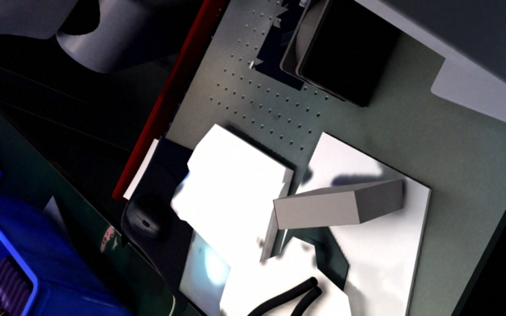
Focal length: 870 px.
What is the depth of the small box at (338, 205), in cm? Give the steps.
Actual size ≈ 15.2 cm
Endpoints: (275, 213), (403, 198)
Size in pixels = √((403 − 275)² + (213 − 198)²) = 129 px
Depth = focal length × actual size / size in pixels = 870 × 15.2 / 129 = 102.5 cm
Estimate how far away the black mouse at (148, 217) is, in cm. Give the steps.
Actual size ≈ 5.6 cm
Endpoints: (135, 231), (161, 205)
Size in pixels = √((161 − 135)² + (231 − 205)²) = 37 px
Depth = focal length × actual size / size in pixels = 870 × 5.6 / 37 = 131.7 cm
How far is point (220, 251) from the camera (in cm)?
120.3
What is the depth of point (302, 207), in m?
1.004
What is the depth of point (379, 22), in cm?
107.2
